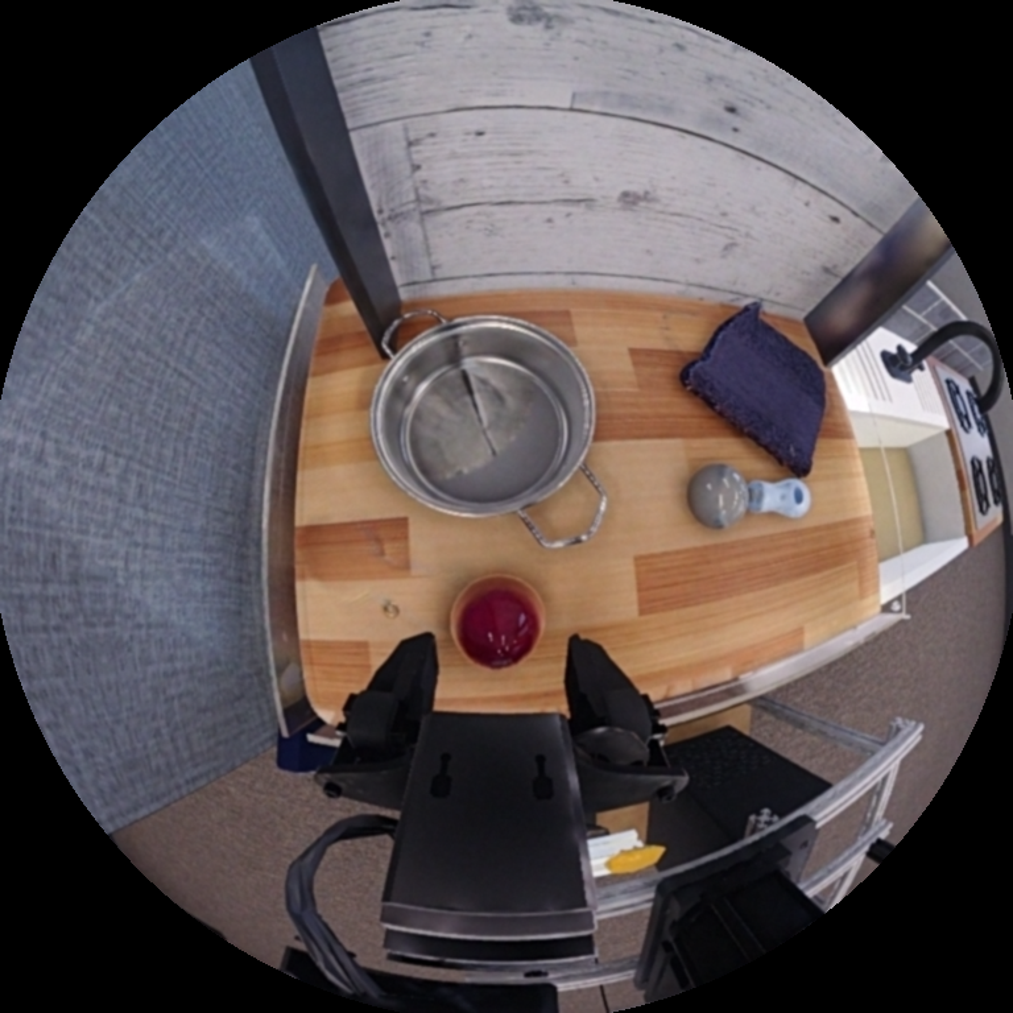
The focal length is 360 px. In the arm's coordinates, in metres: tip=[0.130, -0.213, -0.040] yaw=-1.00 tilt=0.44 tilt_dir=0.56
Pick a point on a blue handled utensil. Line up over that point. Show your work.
Blue handled utensil: at (715, 505)
Spot straight below the gripper: (501, 644)
Gap right in the picture ~ 0.104 m
Gap up in the picture ~ 0.063 m
Picture right, in the arm's axes = (cos(yaw), sin(yaw)) = (cos(-1.00), sin(-1.00)) = (0.540, -0.841)
Picture up, in the arm's axes = (-sin(yaw), cos(yaw)) = (0.841, 0.540)
Move = gap right * picture right + gap up * picture up = 0.104 * (0.540, -0.841) + 0.063 * (0.841, 0.540) = (0.109, -0.053) m
New position = tip + move = (0.130, -0.213) + (0.109, -0.053) = (0.239, -0.266) m
Length of the move = sqrt(0.109**2 + (-0.053)**2) = 0.121 m
Lined up before the move (within 0.02 m)? 0.121 >= 0.02, so no
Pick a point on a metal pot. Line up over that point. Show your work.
Metal pot: at (513, 434)
Spot straight below the gripper: (501, 644)
Gap right in the picture ~ 0.006 m
Gap up in the picture ~ 0.102 m
Picture right, in the arm's axes = (cos(yaw), sin(yaw)) = (cos(-1.00), sin(-1.00)) = (0.540, -0.841)
Picture up, in the arm's axes = (-sin(yaw), cos(yaw)) = (0.841, 0.540)
Move = gap right * picture right + gap up * picture up = 0.006 * (0.540, -0.841) + 0.102 * (0.841, 0.540) = (0.089, 0.050) m
New position = tip + move = (0.130, -0.213) + (0.089, 0.050) = (0.219, -0.163) m
Length of the move = sqrt(0.089**2 + 0.050**2) = 0.102 m
Lined up before the move (within 0.02 m)? 0.102 >= 0.02, so no
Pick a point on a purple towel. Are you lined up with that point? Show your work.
Purple towel: at (743, 362)
Spot straight below the gripper: (501, 644)
Gap right in the picture ~ 0.150 m
Gap up in the picture ~ 0.156 m
Picture right, in the arm's axes = (cos(yaw), sin(yaw)) = (cos(-1.00), sin(-1.00)) = (0.540, -0.841)
Picture up, in the arm's axes = (-sin(yaw), cos(yaw)) = (0.841, 0.540)
Move = gap right * picture right + gap up * picture up = 0.150 * (0.540, -0.841) + 0.156 * (0.841, 0.540) = (0.212, -0.042) m
New position = tip + move = (0.130, -0.213) + (0.212, -0.042) = (0.342, -0.255) m
Length of the move = sqrt(0.212**2 + (-0.042)**2) = 0.216 m
Lined up (within 0.02 m)? 0.216 >= 0.02, so no
